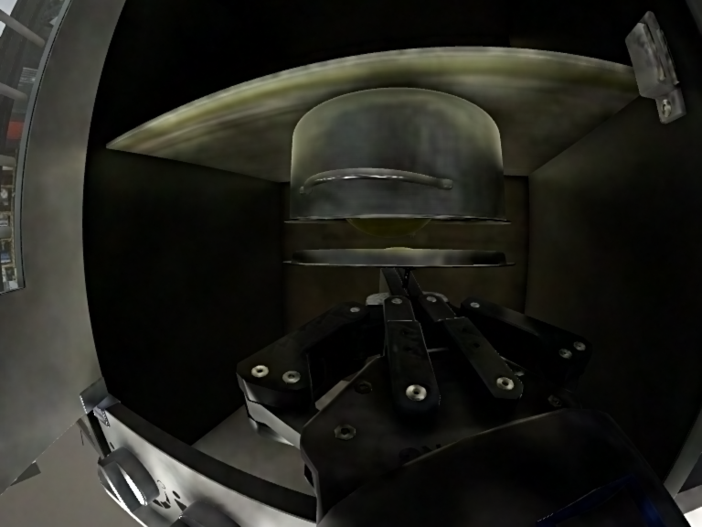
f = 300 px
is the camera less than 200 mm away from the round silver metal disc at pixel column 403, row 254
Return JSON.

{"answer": true}

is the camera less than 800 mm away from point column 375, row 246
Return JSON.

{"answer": true}

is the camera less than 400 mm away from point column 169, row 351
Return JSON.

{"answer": true}

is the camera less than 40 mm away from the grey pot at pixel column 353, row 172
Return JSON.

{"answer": false}

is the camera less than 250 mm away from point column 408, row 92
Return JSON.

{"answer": true}

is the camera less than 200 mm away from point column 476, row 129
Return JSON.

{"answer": true}

